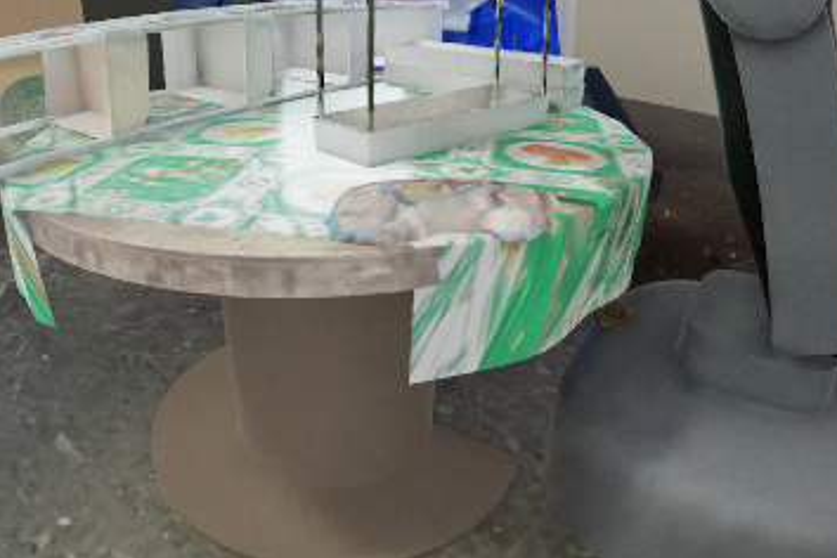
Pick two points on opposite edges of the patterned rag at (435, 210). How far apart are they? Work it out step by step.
Real size ≈ 19.5 cm
Endpoints: (329, 213), (557, 208)
Size in the image = sqrt((557 - 329)^2 + (213 - 208)^2) = 228 px
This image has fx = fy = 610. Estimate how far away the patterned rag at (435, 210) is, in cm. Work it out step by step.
Depth = focal length * real size / size in the image = 610 * 19.5 / 228 = 52.2 cm
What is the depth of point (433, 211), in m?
0.486
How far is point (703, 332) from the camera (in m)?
0.675
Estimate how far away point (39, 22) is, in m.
2.005
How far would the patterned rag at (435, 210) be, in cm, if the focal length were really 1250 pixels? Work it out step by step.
Depth = focal length * real size / size in the image = 1250 * 19.5 / 228 = 106.9 cm
